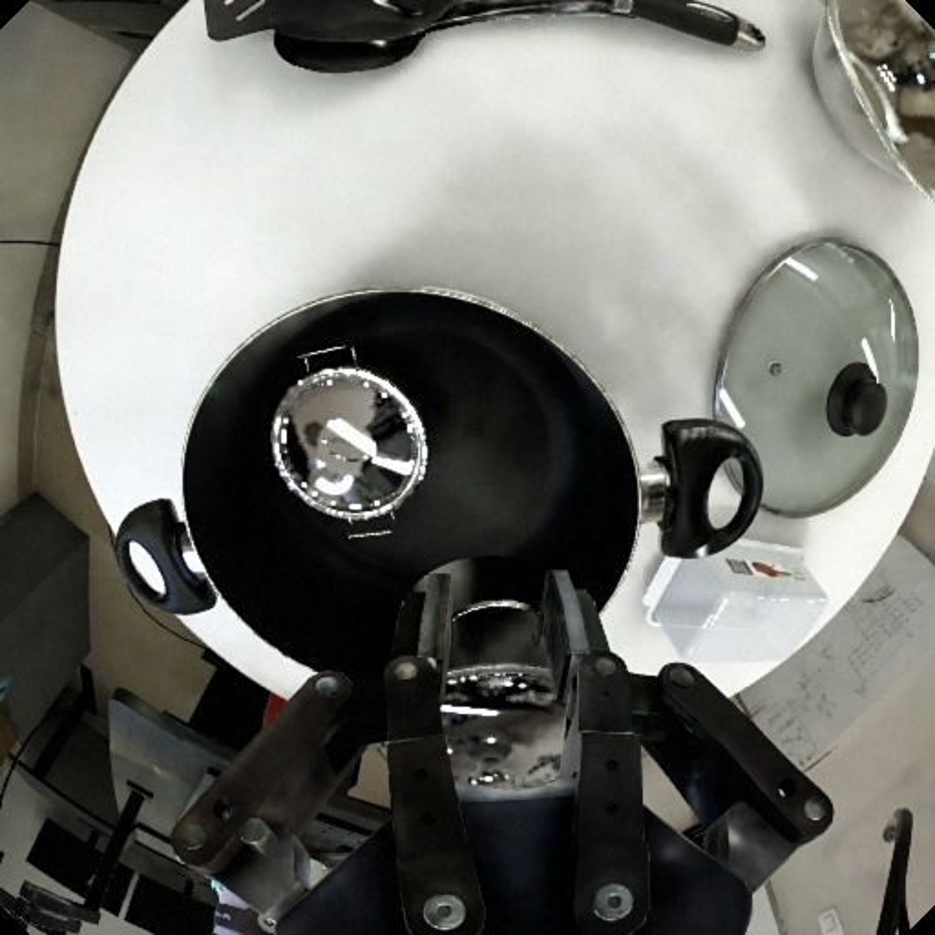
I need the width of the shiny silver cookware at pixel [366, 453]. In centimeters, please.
9.9 cm.
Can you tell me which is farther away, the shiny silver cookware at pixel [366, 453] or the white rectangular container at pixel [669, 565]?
The white rectangular container.
